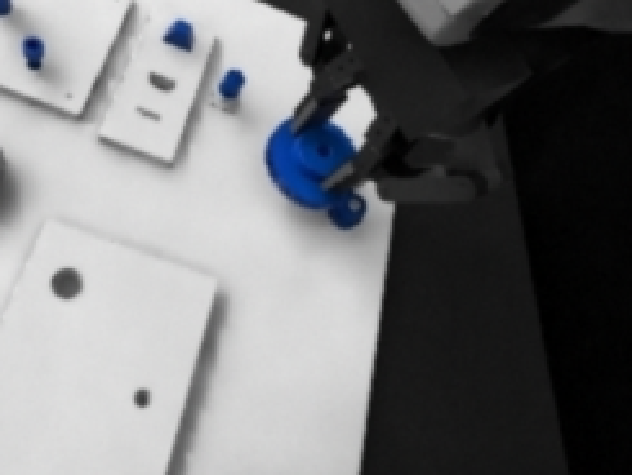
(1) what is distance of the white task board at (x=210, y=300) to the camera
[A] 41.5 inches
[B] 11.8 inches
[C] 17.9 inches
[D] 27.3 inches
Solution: B
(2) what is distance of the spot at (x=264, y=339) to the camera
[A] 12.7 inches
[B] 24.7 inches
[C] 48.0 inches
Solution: A
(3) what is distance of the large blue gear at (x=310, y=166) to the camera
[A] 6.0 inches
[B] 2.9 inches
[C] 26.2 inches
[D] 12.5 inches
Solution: D
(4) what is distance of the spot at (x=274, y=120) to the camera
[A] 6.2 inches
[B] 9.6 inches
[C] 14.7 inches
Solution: C
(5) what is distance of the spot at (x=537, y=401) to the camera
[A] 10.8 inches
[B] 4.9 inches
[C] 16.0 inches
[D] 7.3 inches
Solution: C
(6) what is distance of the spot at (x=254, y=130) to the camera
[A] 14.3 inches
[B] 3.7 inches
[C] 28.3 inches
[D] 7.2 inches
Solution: A
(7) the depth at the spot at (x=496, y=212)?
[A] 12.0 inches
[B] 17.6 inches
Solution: B
